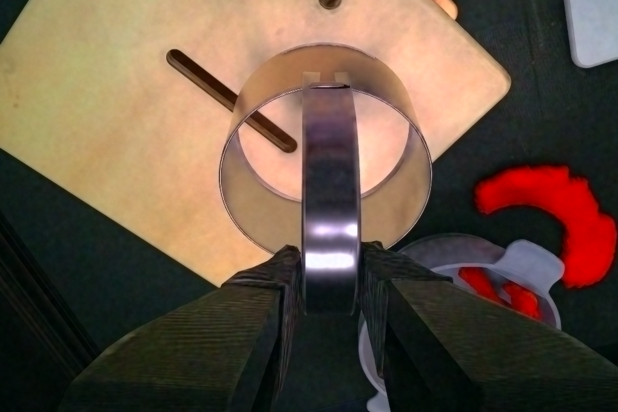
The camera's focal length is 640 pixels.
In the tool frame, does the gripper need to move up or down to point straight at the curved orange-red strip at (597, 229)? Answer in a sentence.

For pointing at the curved orange-red strip at (597, 229), the required vertical shift in the gripper frame is down.

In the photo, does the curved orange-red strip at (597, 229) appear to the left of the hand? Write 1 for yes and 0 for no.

0

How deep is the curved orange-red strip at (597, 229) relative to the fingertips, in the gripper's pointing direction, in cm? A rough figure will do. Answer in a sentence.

Ignoring sideways offset, the curved orange-red strip at (597, 229) is ahead of the fingertips along the tool axis by 20 centimetres.

